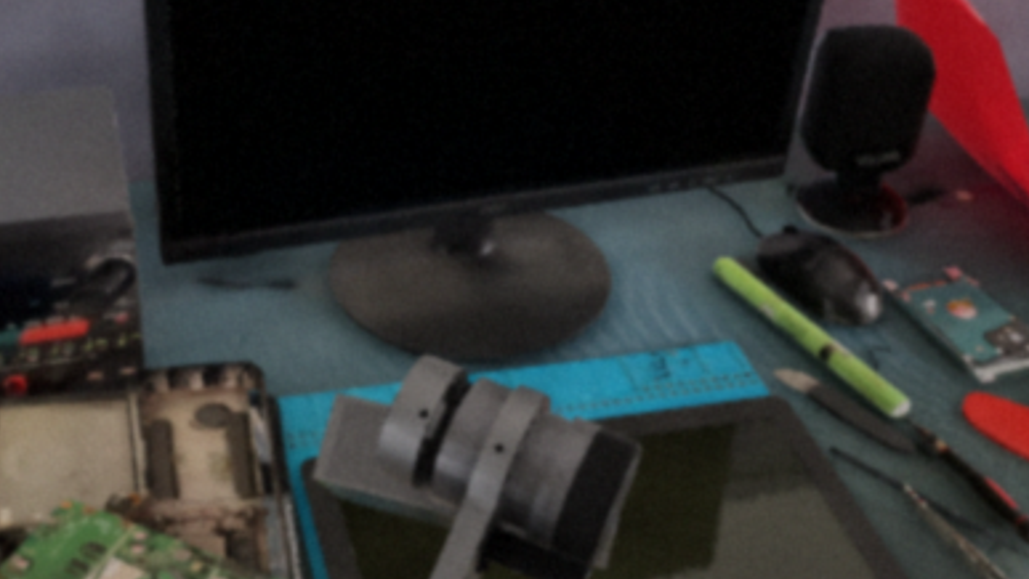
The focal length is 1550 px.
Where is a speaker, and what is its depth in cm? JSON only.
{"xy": [870, 126], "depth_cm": 125.8}
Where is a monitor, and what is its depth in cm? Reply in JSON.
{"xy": [344, 123], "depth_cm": 111.9}
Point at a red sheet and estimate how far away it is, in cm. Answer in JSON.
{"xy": [958, 88], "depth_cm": 133.6}
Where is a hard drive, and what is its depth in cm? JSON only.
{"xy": [934, 304], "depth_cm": 124.5}
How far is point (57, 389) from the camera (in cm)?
112.6
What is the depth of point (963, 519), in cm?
105.0
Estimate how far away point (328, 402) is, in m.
1.139
